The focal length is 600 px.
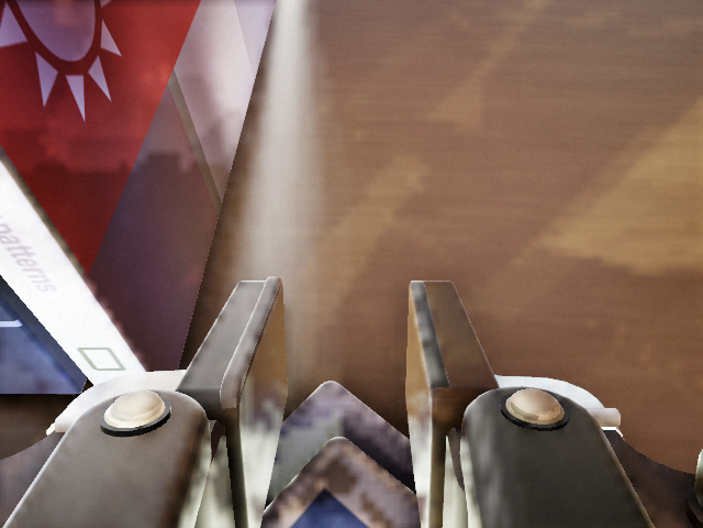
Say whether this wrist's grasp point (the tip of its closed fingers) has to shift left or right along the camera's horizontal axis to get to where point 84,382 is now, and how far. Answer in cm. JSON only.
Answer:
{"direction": "left", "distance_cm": 4.5}

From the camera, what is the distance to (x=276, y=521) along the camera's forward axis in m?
0.075

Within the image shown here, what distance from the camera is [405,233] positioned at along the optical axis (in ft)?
0.440

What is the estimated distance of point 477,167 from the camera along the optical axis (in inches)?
5.85

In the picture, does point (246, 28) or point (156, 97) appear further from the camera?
point (246, 28)

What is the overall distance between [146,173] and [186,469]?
2.55 inches

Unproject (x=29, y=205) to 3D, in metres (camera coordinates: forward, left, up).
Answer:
(0.068, 0.037, 0.007)

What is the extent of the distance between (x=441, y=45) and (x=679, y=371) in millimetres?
120

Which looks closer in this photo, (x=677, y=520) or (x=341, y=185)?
(x=677, y=520)

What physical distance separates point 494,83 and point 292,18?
7.2cm

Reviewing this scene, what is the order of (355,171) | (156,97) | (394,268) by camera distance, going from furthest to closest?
(355,171) → (394,268) → (156,97)

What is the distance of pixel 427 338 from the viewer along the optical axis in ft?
0.236

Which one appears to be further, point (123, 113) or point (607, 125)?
point (607, 125)

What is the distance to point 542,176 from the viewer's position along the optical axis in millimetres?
146

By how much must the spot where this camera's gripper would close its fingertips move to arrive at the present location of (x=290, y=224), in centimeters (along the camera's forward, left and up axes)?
(3.9, 1.2, 2.1)

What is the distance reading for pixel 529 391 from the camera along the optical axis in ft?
0.170

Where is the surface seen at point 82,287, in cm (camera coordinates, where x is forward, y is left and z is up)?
(7.9, 3.5, -0.3)

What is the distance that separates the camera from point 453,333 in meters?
0.073

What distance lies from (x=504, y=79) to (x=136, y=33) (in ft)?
0.366

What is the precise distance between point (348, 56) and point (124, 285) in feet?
0.388

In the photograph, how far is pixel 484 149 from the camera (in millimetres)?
153

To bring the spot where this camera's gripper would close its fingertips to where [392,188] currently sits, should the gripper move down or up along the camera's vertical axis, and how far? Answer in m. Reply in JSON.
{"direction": "up", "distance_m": 0.030}

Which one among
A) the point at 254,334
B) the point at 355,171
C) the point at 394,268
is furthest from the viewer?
the point at 355,171

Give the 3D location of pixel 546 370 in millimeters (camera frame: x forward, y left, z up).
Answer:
(111, -36, -20)

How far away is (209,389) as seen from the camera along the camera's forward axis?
2.40 inches

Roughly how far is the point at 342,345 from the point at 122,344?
4.1 centimetres

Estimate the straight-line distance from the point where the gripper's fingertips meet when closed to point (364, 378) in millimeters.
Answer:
17
